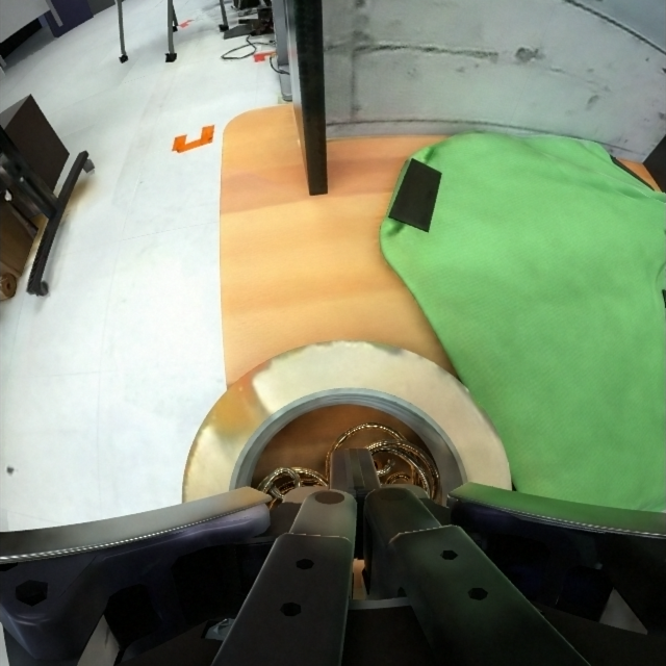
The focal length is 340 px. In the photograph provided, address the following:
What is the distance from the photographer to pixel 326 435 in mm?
130

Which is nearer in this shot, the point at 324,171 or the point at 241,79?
the point at 324,171

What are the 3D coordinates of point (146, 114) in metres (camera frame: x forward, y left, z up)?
(1.097, 0.800, 0.934)

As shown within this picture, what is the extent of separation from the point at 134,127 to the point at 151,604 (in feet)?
5.172

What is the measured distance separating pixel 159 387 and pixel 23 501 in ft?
1.906

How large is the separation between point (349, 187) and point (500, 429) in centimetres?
14.2

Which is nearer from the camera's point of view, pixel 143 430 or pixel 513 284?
pixel 513 284

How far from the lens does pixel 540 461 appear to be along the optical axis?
11.9cm

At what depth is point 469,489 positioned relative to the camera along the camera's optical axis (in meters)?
0.064

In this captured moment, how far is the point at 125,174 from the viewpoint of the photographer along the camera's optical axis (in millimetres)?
959

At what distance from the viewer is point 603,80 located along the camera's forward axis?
0.451 ft

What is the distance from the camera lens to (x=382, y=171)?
0.589 feet

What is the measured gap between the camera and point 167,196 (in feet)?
2.987

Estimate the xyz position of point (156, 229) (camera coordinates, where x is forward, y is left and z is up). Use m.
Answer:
(0.865, 0.510, 0.300)

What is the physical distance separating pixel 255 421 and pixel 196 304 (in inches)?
29.41

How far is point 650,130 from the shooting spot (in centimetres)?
16.9

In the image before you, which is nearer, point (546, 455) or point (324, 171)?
point (546, 455)
